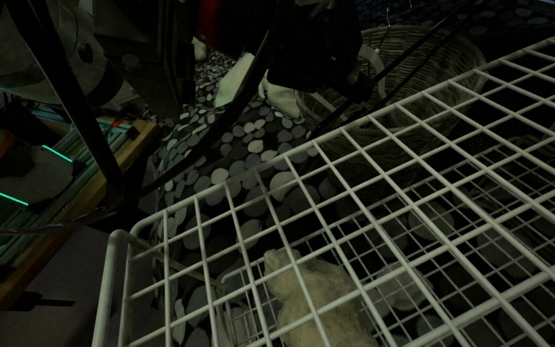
**Find the distance between the spot at [423, 287] and the wire shelf at [98, 329]. Measure in mm. Write numbers in words.**
one hundred sixty-eight millimetres

**Tell me the distance between the camera and the black clothes hanger at [329, 126]. Measure in mm. Write numbers in words.**
two hundred twenty-three millimetres

**what is distance of the wire shelf at [98, 329] to the camera
Measure in mm. Write numbers in words.**
one hundred twelve millimetres

**Depth of the spot at [497, 163] from the viewer? Measure in mm. Write numbers in words.**
one hundred thirty-five millimetres

**From where this photo was taken, how far away is the spot at [429, 34]? Measure in mm. Write numbers in words.**
two hundred forty-four millimetres

**how far away is the white wire rack at [455, 257] from the camera in this shot
Measure in mm. Write numbers in words.**
two hundred seventy-two millimetres

**Quick one: depth of the white clothes hanger at [377, 64]? Measure in mm. Write numbers in words.**
four hundred fifteen millimetres

**How far is it from the spot at [429, 34] over to the white wire rack at [455, 257]? Measure in mm. Write numbers in words.**
two hundred seventy-two millimetres

